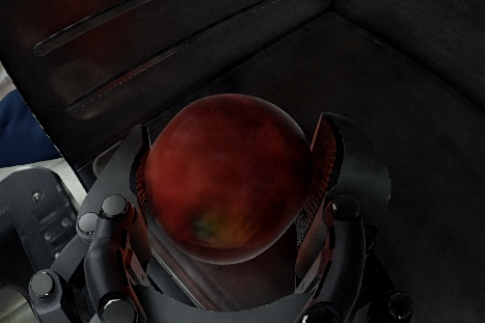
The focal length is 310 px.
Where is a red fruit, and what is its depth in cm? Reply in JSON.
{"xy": [206, 185], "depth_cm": 8.5}
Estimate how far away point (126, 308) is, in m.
0.054
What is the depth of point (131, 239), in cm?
8.6
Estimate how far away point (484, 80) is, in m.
0.175
